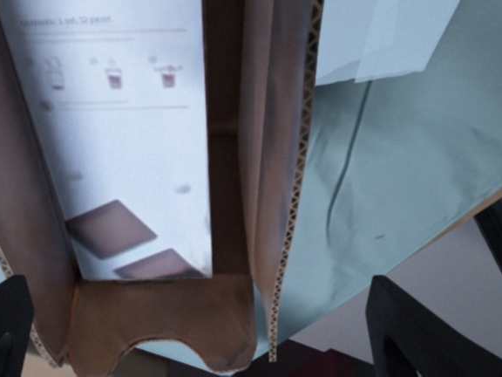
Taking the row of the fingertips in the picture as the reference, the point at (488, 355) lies below it.
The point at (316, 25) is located 3.0 inches from the end effector's fingertips.
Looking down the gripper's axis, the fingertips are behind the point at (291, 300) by 12.0 inches.
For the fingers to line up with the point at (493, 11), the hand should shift 7.3 inches to the right.
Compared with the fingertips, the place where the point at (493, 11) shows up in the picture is higher.
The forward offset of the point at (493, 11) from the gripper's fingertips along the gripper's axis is 9.7 inches.
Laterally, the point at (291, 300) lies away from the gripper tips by 3.3 inches to the right.
